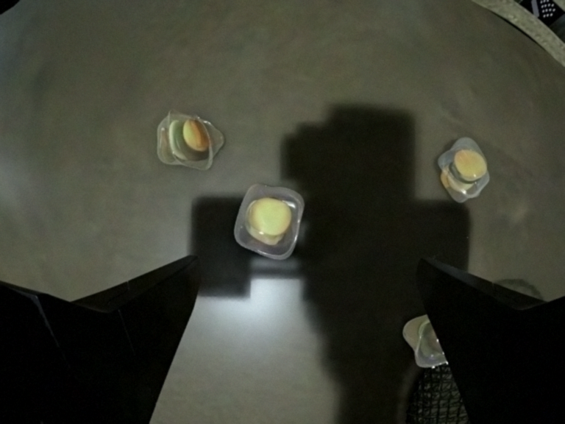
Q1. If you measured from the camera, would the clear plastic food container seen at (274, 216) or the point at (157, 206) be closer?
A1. Weighing the clear plastic food container seen at (274, 216) against the point at (157, 206) for camera distance, the nearer is the clear plastic food container seen at (274, 216).

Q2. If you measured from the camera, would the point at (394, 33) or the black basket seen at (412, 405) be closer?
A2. Weighing the point at (394, 33) against the black basket seen at (412, 405) for camera distance, the nearer is the black basket seen at (412, 405).

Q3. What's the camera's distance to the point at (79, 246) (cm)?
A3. The distance between the lens and the point at (79, 246) is 19.7 centimeters.

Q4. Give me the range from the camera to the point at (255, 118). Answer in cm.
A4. The distance between the lens and the point at (255, 118) is 20.2 centimeters.

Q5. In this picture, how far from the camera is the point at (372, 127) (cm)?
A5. The point at (372, 127) is at a depth of 20.0 centimeters.

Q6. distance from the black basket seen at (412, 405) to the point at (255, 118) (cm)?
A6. Measured point to point, the black basket seen at (412, 405) and the point at (255, 118) are 24.9 centimeters apart.

